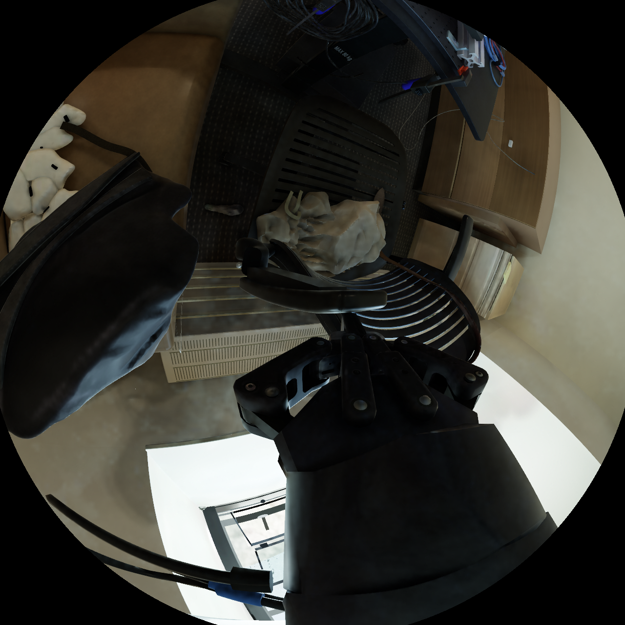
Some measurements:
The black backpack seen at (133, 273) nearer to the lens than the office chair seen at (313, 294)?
No.
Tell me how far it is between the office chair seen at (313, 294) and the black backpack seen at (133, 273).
188 millimeters.
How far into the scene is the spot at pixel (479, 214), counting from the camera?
865 millimeters.
